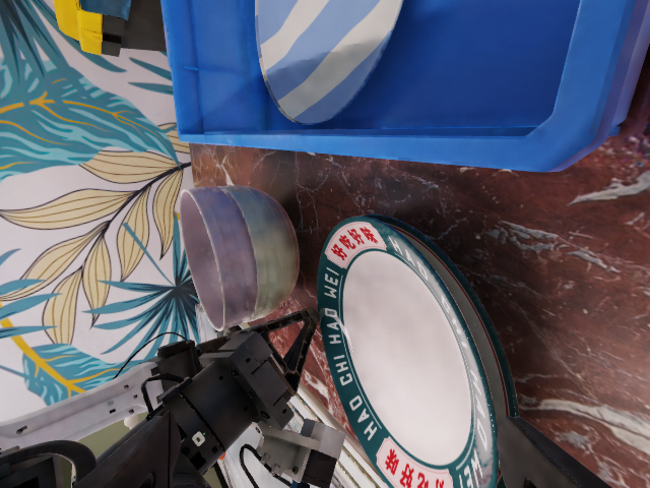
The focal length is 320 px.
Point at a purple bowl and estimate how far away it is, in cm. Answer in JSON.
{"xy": [231, 257], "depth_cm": 28.3}
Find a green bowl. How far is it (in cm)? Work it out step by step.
Position in the image: (280, 233)
Edge pixels: (253, 188), (276, 310)
Size in pixels = √((276 − 253)² + (310 − 188)²) = 124 px
True size ≈ 13.0 cm
Depth = focal length × true size ÷ size in pixels = 320 × 13.0 ÷ 124 = 33.5 cm
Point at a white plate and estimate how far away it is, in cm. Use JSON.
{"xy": [417, 343], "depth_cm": 20.8}
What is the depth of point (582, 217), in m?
0.150
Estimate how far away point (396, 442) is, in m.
0.244
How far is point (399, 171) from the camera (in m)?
0.233
